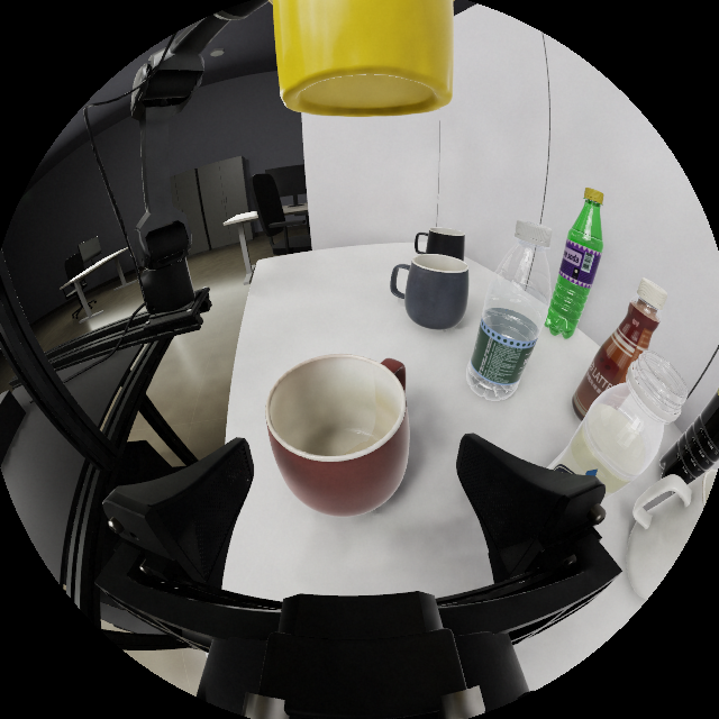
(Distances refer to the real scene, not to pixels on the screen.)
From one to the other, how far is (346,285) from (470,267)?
0.322 meters

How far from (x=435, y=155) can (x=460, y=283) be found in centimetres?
61.3

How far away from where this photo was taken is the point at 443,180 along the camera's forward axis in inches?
24.70

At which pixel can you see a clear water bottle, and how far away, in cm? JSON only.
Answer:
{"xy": [511, 312], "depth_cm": 18.0}

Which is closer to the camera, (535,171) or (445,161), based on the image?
(535,171)

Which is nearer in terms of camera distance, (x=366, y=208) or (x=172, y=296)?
(x=172, y=296)

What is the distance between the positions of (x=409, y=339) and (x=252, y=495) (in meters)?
0.258

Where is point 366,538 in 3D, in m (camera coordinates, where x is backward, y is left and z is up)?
(-0.151, -0.005, -0.125)

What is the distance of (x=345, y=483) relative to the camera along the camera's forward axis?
0.389 feet

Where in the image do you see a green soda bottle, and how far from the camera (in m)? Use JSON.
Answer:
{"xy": [564, 305], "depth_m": 0.297}

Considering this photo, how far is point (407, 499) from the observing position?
17.3 cm

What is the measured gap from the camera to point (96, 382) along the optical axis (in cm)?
28.2

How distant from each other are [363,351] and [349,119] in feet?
2.338

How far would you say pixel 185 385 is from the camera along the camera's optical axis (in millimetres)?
1344

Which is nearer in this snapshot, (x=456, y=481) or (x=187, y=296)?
(x=456, y=481)

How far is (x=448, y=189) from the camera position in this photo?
2.038 ft

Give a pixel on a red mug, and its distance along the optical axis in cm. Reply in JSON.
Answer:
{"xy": [334, 406], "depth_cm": 20.7}

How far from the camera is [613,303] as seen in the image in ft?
0.885

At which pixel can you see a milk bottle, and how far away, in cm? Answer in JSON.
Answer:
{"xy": [606, 449], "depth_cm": 8.1}

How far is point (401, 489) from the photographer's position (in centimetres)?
18.1

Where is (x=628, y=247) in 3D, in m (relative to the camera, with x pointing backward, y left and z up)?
(-0.213, -0.413, 0.172)

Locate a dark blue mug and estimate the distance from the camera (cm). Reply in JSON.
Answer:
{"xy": [435, 282], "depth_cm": 30.0}
